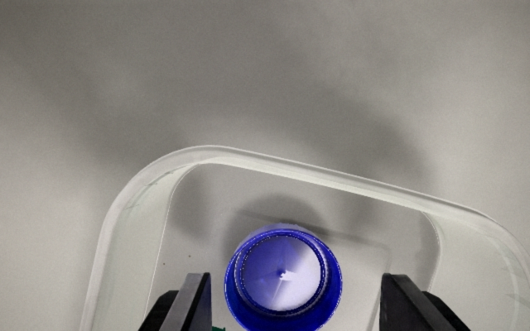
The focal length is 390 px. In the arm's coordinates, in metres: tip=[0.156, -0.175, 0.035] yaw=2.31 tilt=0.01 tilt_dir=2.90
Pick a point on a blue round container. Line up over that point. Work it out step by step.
Blue round container: at (268, 294)
Spot straight below the gripper: (288, 271)
Error right in the image ≈ -0.008 m
Error up in the image ≈ -0.009 m
Image right, in the arm's axes = (cos(yaw), sin(yaw)) = (cos(2.31), sin(2.31)) = (-0.674, 0.739)
Image up, in the arm's axes = (-sin(yaw), cos(yaw)) = (-0.739, -0.674)
Move = error right * image right + error up * image up = -0.008 * (-0.674, 0.739) + (-0.009) * (-0.739, -0.674) = (0.012, 0.000) m
Goal = tip + move = (0.156, -0.175) + (0.012, 0.000) = (0.168, -0.175) m
Length of the move = sqrt(0.012^2 + 0.000^2) = 0.012 m
Lined up before moving (within 0.02 m)? 0.012 < 0.02, so yes
